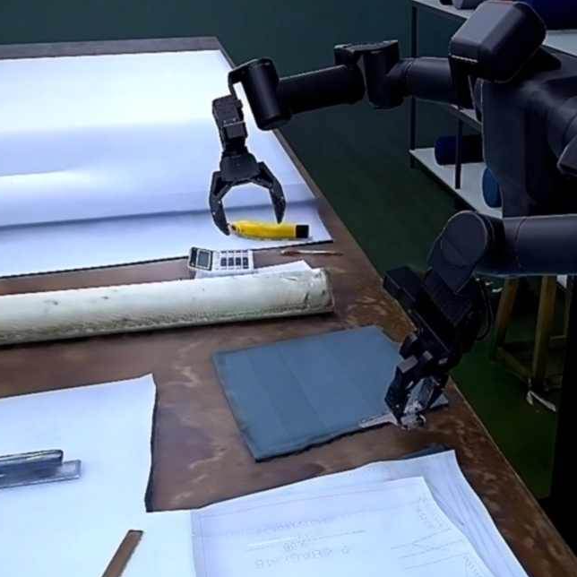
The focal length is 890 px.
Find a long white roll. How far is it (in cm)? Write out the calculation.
Location: (162, 309)
Opposite edges: (121, 285), (126, 332)
Apparent size = √((126 - 121)² + (332 - 285)²) = 47 px
Actual size ≈ 9.3 cm
Depth = focal length · actual size / apparent size = 890 · 9.3 / 47 = 176.1 cm
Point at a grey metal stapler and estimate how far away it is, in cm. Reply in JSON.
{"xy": [49, 472], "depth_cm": 135.1}
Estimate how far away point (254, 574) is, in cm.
115.1
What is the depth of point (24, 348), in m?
1.754
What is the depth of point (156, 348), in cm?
175.0
